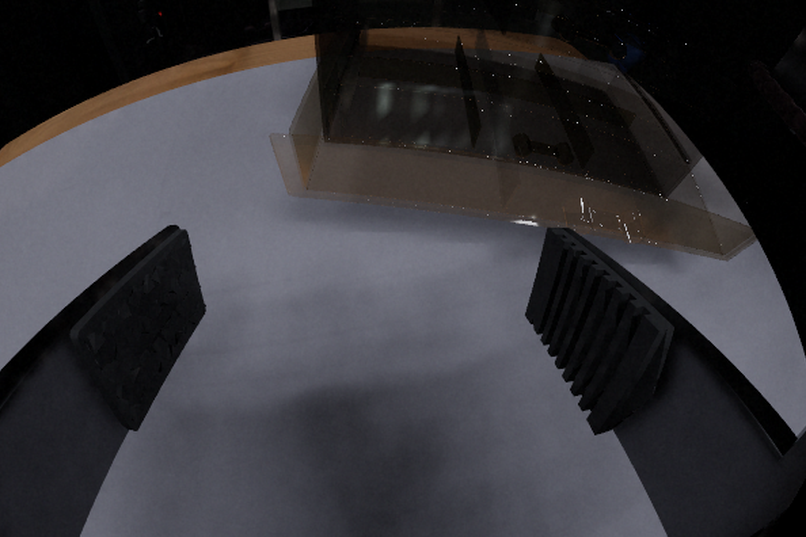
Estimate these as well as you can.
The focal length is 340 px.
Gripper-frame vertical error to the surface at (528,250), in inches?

The gripper should go 1.1 in down.

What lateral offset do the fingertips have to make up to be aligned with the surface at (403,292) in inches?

It's 0.5 in right.

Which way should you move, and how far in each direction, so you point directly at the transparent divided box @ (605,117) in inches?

Roughly 4.7 in right and 1.6 in up.

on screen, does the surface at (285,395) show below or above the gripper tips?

In the image, the surface at (285,395) is below the gripper tips.

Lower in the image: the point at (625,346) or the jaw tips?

The point at (625,346) is lower in the image.

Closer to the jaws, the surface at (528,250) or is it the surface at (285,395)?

My pick is the surface at (285,395).

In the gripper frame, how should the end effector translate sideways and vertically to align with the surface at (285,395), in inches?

It's 1.2 in left and 2.4 in down.

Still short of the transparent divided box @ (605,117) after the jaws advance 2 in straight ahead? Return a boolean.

true

